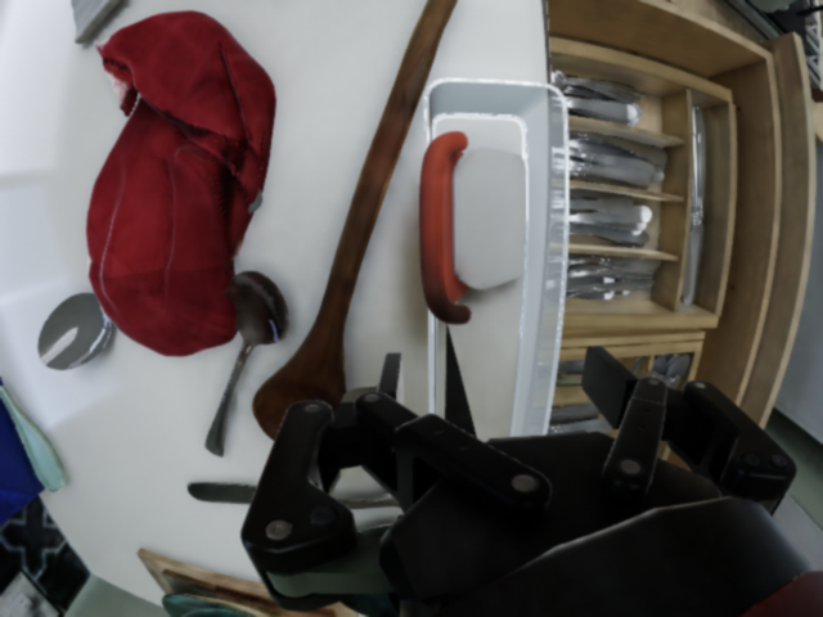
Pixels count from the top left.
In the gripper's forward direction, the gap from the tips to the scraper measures 1.7 centimetres.
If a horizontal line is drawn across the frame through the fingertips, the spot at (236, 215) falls above it.
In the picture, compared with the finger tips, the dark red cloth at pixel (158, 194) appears higher.
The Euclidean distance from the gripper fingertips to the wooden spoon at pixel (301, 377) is 11.4 centimetres.
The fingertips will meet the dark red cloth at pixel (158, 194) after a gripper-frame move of 18.9 centimetres left, 8.4 centimetres up and 3.3 centimetres forward.
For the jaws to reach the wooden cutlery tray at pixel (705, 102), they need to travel 31.7 centimetres right, 22.5 centimetres up and 21.0 centimetres forward.
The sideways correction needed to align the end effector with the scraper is 0.2 centimetres left.
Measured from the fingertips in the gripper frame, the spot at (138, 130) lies 20.7 centimetres left, 12.8 centimetres up and 3.3 centimetres forward.
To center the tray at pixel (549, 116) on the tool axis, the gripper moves 2.4 centimetres right and 11.2 centimetres up.
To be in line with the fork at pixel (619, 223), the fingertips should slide 19.5 centimetres right.
